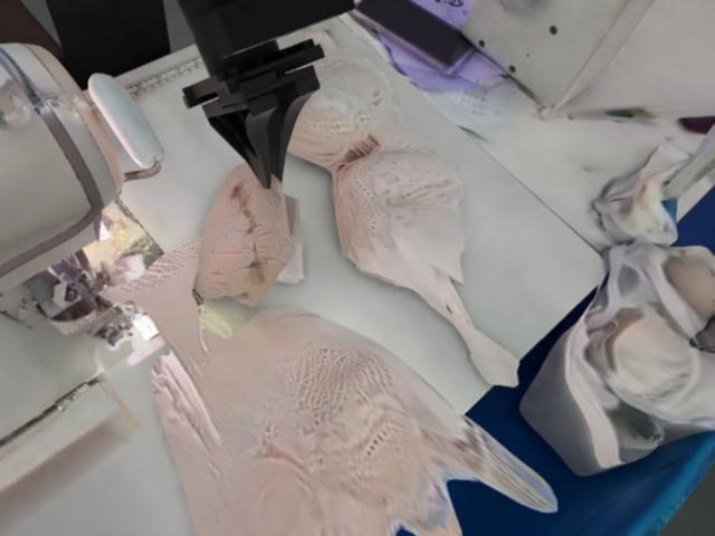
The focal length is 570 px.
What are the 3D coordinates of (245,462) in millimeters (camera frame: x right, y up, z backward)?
(-92, -160, -466)

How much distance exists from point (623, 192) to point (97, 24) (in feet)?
2.346

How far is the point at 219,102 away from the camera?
1.403 feet

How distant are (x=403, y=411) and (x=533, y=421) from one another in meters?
0.297

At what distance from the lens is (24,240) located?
1.175ft

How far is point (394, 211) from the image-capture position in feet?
1.821

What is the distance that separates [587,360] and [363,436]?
0.274 m

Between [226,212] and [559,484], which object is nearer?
[226,212]

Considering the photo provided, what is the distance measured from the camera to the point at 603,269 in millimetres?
640

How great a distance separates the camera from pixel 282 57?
0.403 meters

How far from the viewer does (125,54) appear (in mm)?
808

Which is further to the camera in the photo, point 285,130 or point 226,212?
point 226,212

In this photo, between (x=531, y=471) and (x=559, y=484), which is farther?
(x=559, y=484)

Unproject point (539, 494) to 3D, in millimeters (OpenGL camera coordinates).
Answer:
(173, -216, -541)

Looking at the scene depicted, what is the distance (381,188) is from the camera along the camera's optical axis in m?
0.570

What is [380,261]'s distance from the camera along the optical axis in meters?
0.551

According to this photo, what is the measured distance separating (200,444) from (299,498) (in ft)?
0.306
